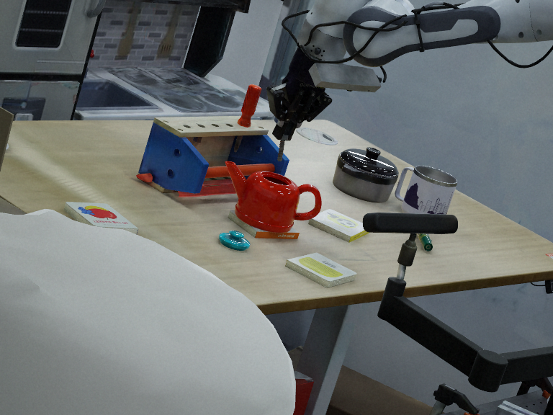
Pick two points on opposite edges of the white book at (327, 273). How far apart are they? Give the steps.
Physical size: about 9.8 cm
Edges: (296, 257), (346, 283)
Apparent size = sqrt((346 - 296)^2 + (283 - 257)^2) = 56 px
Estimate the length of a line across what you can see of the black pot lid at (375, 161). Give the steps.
Physical size: about 11.5 cm
Edges: (342, 151), (397, 169)
Apparent size = sqrt((397 - 342)^2 + (169 - 151)^2) = 58 px
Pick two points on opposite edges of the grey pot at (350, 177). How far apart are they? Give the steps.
Physical size: about 11.9 cm
Edges: (334, 172), (391, 192)
Apparent size = sqrt((391 - 334)^2 + (192 - 172)^2) = 60 px
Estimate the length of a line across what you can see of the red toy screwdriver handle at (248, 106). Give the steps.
Physical size: about 8.2 cm
Edges: (243, 126), (255, 85)
Apparent size = sqrt((255 - 243)^2 + (126 - 85)^2) = 43 px
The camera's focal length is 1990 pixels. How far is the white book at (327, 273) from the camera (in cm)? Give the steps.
Distance from the camera = focal length * physical size / apparent size = 1990 * 9.8 / 56 = 348.2 cm
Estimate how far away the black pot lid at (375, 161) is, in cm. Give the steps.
Distance from the camera = focal length * physical size / apparent size = 1990 * 11.5 / 58 = 394.6 cm
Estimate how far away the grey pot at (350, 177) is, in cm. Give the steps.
Distance from the camera = focal length * physical size / apparent size = 1990 * 11.9 / 60 = 394.7 cm
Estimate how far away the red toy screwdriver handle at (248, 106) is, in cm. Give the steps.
Distance from the camera = focal length * physical size / apparent size = 1990 * 8.2 / 43 = 379.5 cm
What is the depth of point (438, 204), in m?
3.881
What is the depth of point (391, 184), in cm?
393.6
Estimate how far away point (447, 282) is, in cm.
361.2
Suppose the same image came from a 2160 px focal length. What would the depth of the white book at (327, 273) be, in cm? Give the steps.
Distance from the camera = focal length * physical size / apparent size = 2160 * 9.8 / 56 = 378.0 cm
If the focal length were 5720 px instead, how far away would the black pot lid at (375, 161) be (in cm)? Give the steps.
Distance from the camera = focal length * physical size / apparent size = 5720 * 11.5 / 58 = 1134.1 cm
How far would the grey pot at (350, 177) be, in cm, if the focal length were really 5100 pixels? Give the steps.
Distance from the camera = focal length * physical size / apparent size = 5100 * 11.9 / 60 = 1011.5 cm
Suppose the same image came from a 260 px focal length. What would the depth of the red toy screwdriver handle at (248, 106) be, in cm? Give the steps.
Distance from the camera = focal length * physical size / apparent size = 260 * 8.2 / 43 = 49.6 cm
